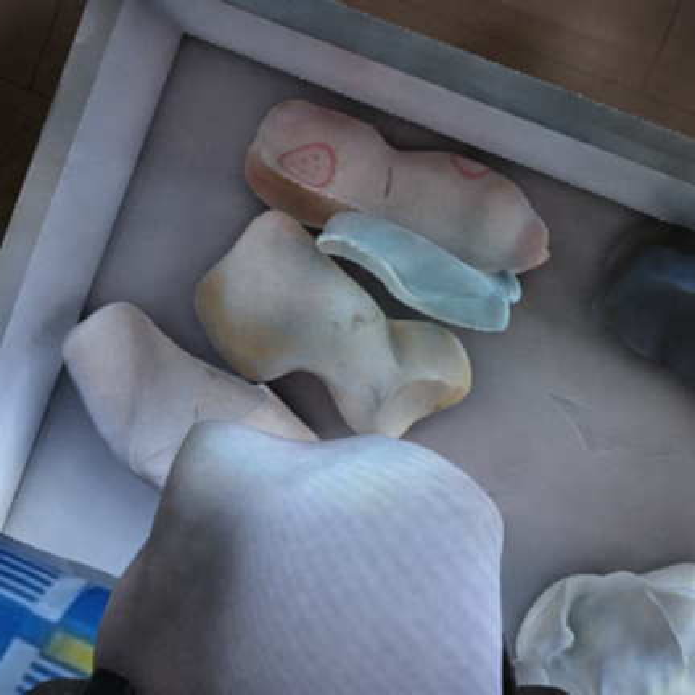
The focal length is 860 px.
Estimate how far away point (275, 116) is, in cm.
40.6
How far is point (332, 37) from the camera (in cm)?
33.8
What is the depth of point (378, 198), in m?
0.417
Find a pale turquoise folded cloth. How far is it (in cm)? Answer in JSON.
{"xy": [411, 272], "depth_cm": 39.0}
